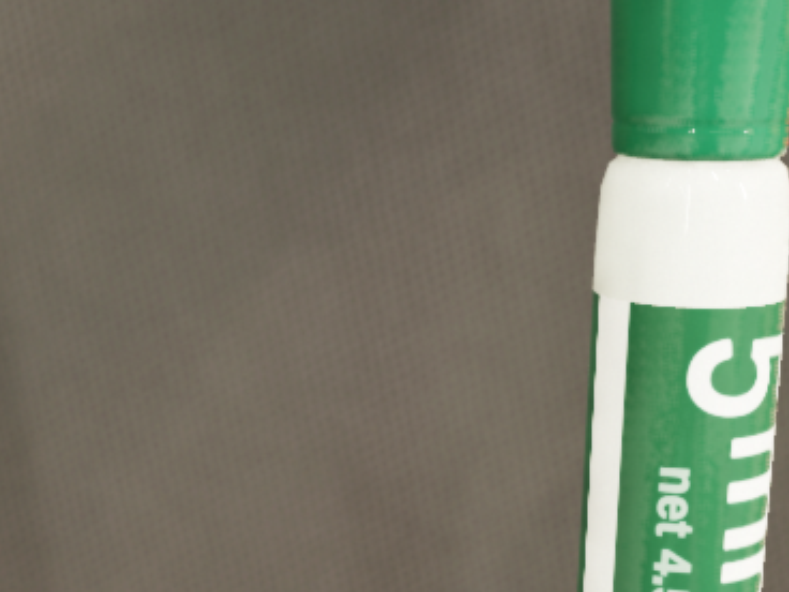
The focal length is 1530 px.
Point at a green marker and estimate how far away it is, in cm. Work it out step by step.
Location: (678, 543)
Edge pixels: (578, 539), (765, 550)
Size in the image = sqrt((765 - 578)**2 + (550 - 539)**2) = 187 px
True size ~ 1.7 cm
Depth = focal length * true size / size in the image = 1530 * 1.7 / 187 = 13.9 cm
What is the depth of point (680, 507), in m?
0.140
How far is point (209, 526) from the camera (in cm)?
24.0
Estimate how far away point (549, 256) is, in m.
0.228
